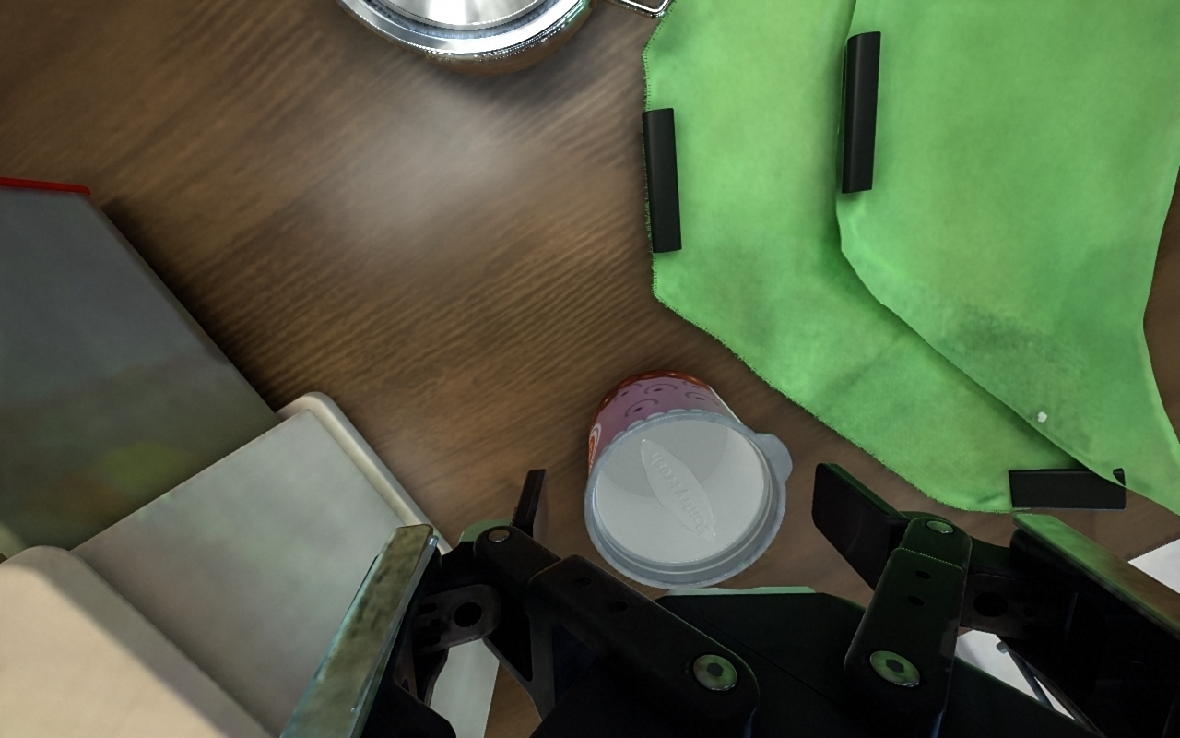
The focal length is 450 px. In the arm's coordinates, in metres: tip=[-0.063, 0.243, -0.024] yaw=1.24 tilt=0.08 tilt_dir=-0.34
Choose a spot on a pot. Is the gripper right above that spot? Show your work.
Pot: at (488, 68)
Spot straight below the gripper: (659, 437)
Offset right in the picture ≈ -0.061 m
Offset up in the picture ≈ 0.139 m
Picture right, in the arm's axes = (cos(yaw), sin(yaw)) = (cos(1.24), sin(1.24)) = (0.325, 0.946)
Picture up, in the arm's axes = (-sin(yaw), cos(yaw)) = (-0.946, 0.325)
Move = offset right × picture right + offset up × picture up = -0.061 × (0.325, 0.946) + 0.139 × (-0.946, 0.325) = (-0.151, -0.013) m
Goal = tip + move = (-0.063, 0.243) + (-0.151, -0.013) = (-0.214, 0.230) m
Distance to move = √((-0.151)² + (-0.013)²) = 0.152 m
Lined up (within 0.02 m)? 0.152 ≥ 0.02, so no
